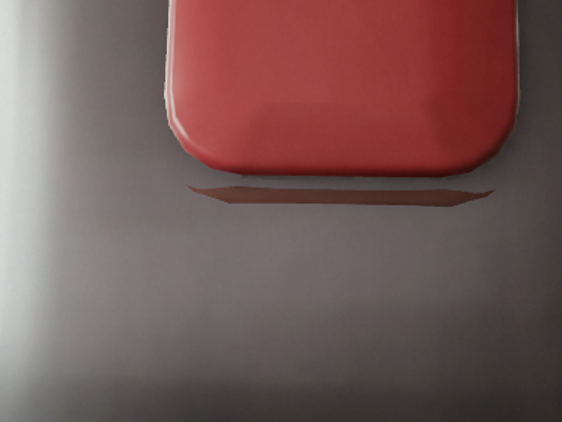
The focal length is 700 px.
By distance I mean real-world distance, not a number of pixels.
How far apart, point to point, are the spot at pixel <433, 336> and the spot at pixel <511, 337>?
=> 0.7 cm.
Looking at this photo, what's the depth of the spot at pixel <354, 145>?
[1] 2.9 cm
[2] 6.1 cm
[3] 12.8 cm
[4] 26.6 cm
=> [2] 6.1 cm
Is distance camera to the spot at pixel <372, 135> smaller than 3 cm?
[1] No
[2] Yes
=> [1] No
